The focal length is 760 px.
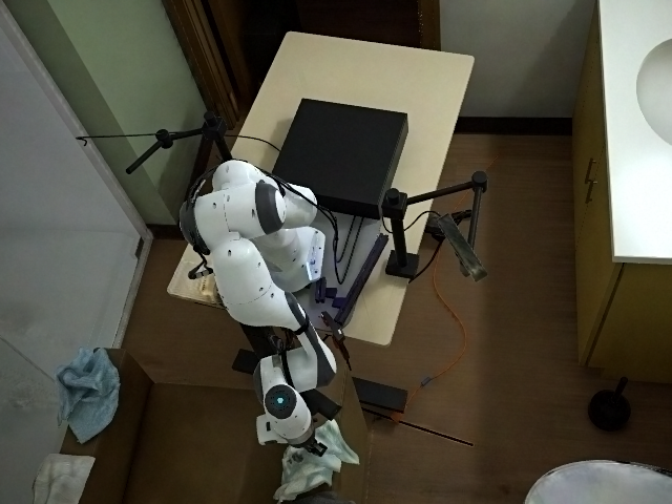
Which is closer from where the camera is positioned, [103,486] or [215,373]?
[103,486]

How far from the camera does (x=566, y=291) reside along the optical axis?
2.881m

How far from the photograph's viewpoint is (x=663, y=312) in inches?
87.16

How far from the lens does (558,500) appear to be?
81.10 inches

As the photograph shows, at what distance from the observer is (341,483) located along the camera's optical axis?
205.9 centimetres

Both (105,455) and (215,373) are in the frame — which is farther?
(215,373)

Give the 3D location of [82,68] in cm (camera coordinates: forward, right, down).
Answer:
(240.1, -80.4, -58.1)

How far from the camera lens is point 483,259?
118.11 inches

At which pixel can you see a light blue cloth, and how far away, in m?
(88, 382), 2.091 m

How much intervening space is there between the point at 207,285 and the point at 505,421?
1173 millimetres

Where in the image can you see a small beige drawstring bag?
(64, 483)

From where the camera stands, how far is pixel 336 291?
2.144 meters

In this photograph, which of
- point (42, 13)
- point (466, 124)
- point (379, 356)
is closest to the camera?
point (42, 13)

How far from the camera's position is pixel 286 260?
2.011 meters

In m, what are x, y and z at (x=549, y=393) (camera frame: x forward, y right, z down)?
(2.686, 0.758, 0.501)

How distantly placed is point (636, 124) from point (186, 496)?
1.679 m

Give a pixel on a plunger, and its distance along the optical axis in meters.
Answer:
[603, 414], 2.539 meters

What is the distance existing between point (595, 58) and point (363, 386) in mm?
1382

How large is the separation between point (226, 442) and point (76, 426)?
429 millimetres

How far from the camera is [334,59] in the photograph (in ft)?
8.638
